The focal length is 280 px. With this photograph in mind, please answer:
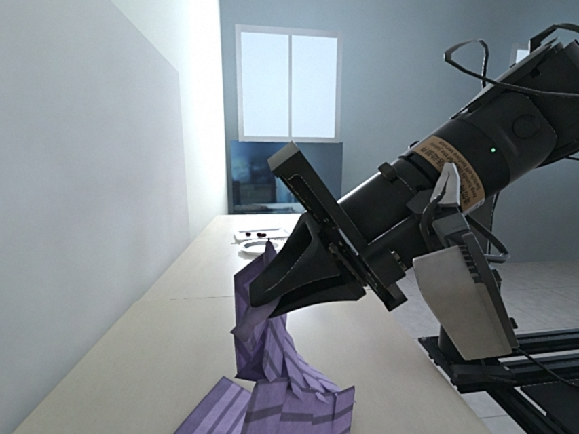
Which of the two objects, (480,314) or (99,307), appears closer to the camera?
(480,314)

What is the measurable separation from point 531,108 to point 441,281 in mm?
123

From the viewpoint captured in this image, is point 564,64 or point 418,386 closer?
point 564,64

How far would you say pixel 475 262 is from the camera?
105 mm

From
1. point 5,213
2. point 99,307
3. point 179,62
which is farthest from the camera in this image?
point 179,62

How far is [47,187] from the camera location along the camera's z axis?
50.3 cm

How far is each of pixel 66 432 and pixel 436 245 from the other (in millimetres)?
570

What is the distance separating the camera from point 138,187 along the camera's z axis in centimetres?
85.3

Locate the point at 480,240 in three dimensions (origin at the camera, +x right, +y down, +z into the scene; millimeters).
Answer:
(319, 39, 452)

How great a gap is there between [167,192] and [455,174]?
1108mm

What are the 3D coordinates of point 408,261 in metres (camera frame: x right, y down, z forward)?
(0.074, 0.027, 0.170)

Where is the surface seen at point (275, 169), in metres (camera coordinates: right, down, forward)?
(-0.007, -0.026, 0.151)

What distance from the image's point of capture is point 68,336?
1.793 ft

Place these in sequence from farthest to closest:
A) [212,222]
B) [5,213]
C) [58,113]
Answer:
1. [212,222]
2. [58,113]
3. [5,213]

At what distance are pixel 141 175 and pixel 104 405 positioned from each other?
60.7cm

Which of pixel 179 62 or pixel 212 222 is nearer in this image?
pixel 179 62

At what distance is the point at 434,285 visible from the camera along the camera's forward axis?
113 millimetres

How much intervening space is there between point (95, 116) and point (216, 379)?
24.01 inches

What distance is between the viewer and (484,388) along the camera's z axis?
1.590 ft

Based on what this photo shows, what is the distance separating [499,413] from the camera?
127.0cm

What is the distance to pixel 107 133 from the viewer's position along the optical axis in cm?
69.2

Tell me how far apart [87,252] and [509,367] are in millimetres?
863

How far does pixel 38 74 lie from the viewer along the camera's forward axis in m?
0.487
